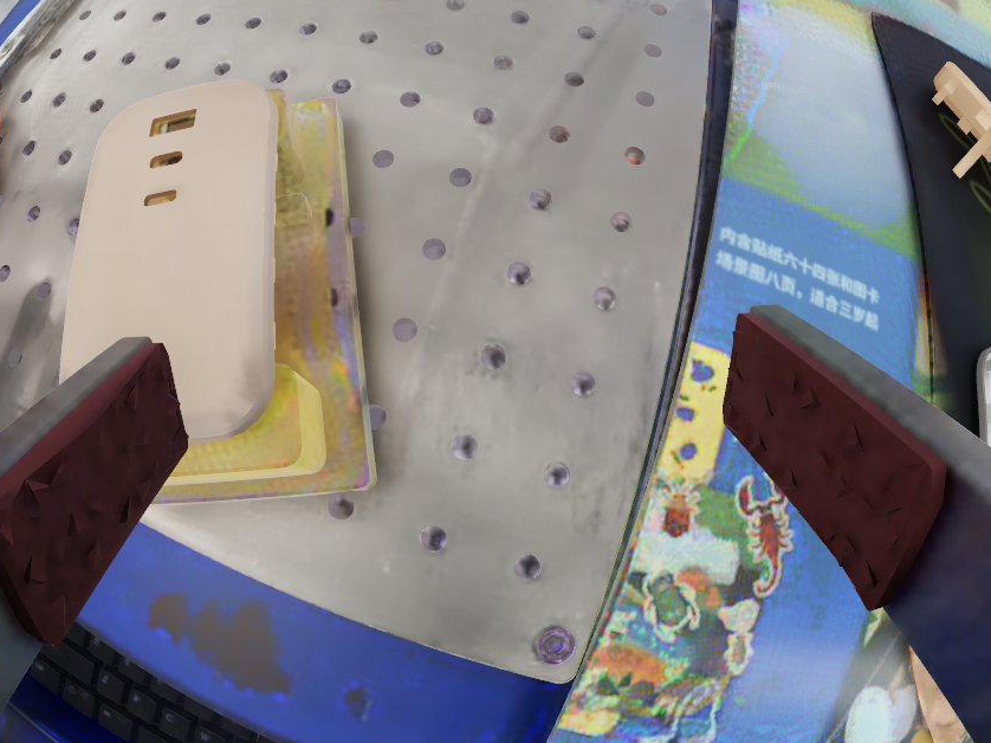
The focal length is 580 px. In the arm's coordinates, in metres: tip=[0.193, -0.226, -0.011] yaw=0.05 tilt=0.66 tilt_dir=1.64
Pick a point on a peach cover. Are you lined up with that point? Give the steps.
Peach cover: pixel (130, 247)
Where the gripper would land if lowered straight down: (461, 446)
Offset right in the image ≈ -0.070 m
Offset up in the image ≈ 0.040 m
Image right, in the arm's axes = (cos(yaw), sin(yaw)) = (cos(0.05), sin(0.05)) = (0.999, 0.050)
Image up, in the arm's axes = (-sin(yaw), cos(yaw)) = (-0.050, 0.999)
Move = offset right × image right + offset up × image up = -0.070 × (0.999, 0.050) + 0.040 × (-0.050, 0.999) = (-0.072, 0.036) m
New position = tip + move = (0.193, -0.226) + (-0.072, 0.036) = (0.121, -0.190) m
Length of the move = √((-0.072)² + 0.036²) = 0.080 m
Lined up (within 0.02 m)? 0.080 ≥ 0.02, so no
